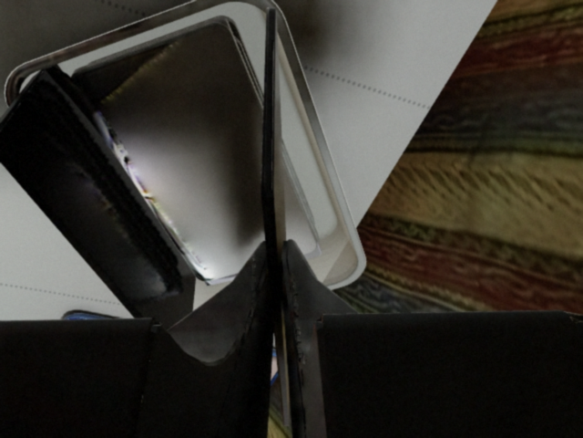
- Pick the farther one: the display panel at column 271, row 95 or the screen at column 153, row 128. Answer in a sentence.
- Of the display panel at column 271, row 95 and the screen at column 153, row 128, the one farther from the camera is the screen.
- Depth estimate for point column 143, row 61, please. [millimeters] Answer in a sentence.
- The depth of point column 143, row 61 is 224mm.
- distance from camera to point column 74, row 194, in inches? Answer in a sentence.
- In this image, the depth of point column 74, row 194 is roughly 8.9in.
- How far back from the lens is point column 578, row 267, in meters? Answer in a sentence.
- The z-distance from the camera to point column 578, row 267 is 0.213m.
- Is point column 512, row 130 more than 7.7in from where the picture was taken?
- Yes.
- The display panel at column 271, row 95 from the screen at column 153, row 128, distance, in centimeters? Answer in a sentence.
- The display panel at column 271, row 95 and the screen at column 153, row 128 are 14.3cm apart.
